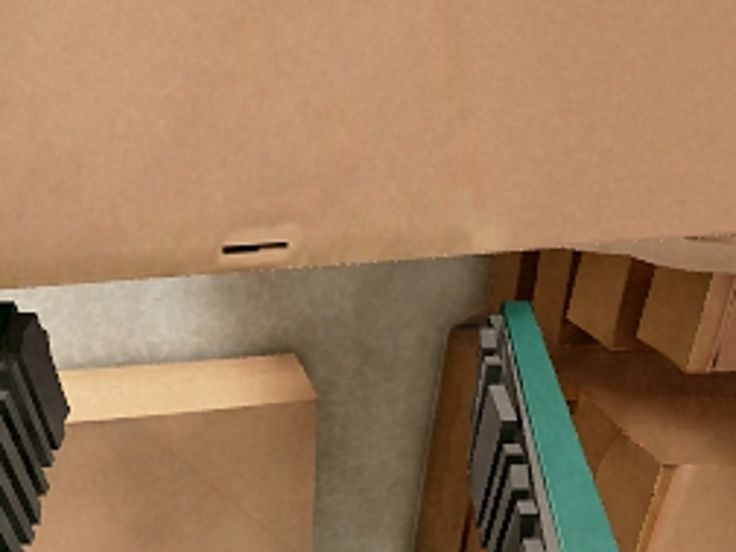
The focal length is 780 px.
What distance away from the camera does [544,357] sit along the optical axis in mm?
107

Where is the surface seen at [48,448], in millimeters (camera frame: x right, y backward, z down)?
(-49, -116, 26)

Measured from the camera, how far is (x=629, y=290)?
1.283 ft

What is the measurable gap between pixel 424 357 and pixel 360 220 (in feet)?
1.482

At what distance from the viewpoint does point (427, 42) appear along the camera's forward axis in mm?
96

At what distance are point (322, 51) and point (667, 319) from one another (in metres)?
0.304

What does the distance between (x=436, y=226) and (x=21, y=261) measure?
0.052 metres

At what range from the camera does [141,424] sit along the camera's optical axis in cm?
41.6

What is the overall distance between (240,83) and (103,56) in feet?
0.051

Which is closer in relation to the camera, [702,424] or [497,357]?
[497,357]

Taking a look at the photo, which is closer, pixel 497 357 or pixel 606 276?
pixel 497 357

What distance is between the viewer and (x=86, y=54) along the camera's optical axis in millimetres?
86

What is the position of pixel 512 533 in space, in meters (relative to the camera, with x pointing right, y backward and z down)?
(0.017, -0.093, 0.031)

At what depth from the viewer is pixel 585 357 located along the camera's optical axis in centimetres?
48.1

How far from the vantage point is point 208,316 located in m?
0.489

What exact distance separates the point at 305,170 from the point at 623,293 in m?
0.324

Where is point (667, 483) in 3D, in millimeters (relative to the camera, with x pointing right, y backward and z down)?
(128, -341, 89)

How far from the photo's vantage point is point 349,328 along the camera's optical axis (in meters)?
0.521

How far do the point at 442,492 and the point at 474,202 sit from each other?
18.18 inches

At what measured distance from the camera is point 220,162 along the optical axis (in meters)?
0.093
